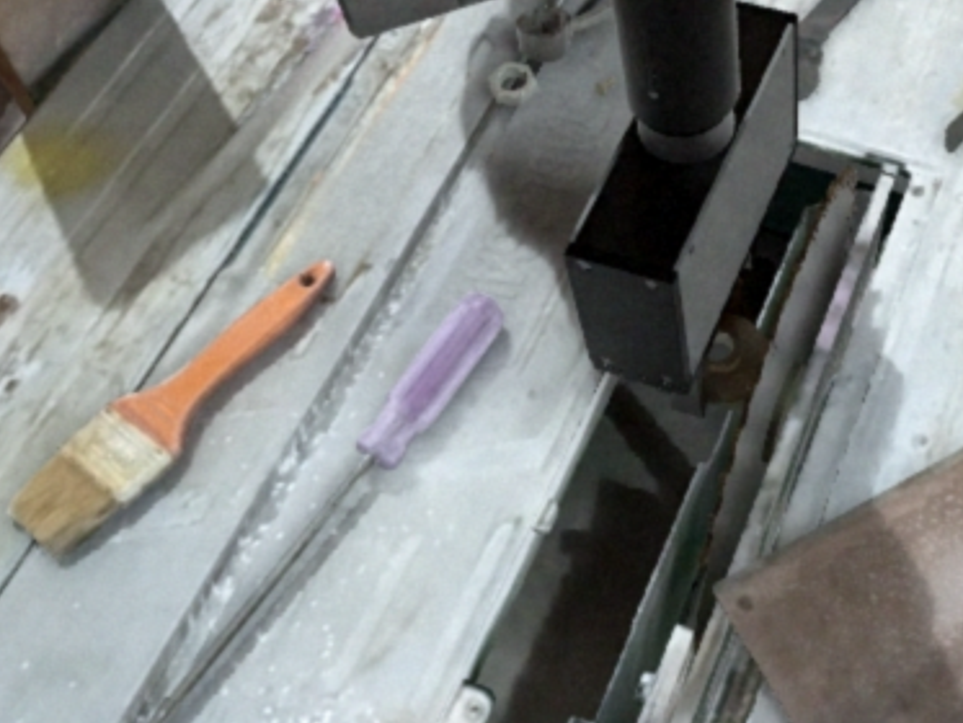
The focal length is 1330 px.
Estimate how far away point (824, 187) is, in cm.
101.9
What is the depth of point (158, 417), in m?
0.618
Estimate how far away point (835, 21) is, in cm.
75.4
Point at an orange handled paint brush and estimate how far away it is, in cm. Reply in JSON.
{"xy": [70, 484], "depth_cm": 60.1}
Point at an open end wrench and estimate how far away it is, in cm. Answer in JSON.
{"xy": [809, 76], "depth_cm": 73.3}
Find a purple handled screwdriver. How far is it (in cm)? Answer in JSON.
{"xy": [427, 373], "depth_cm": 61.5}
